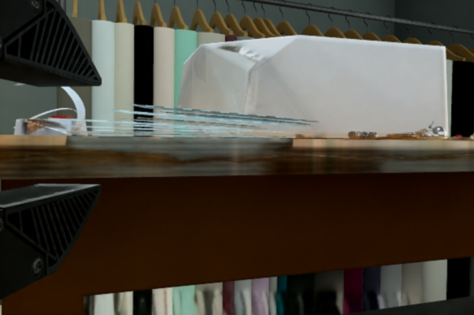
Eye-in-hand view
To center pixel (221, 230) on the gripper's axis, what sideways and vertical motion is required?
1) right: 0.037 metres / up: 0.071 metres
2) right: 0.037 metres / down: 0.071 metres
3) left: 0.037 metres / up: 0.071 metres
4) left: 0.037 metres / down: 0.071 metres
2
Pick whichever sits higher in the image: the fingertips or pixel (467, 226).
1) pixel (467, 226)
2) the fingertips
2
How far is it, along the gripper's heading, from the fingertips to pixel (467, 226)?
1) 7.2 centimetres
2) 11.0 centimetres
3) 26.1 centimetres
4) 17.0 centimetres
3
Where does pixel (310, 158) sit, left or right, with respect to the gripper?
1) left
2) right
2
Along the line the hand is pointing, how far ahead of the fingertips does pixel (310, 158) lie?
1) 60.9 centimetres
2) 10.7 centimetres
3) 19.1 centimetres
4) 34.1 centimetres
2
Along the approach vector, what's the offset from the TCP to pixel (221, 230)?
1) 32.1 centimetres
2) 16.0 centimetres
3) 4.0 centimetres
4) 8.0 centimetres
2
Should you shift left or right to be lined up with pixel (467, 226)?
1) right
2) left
1
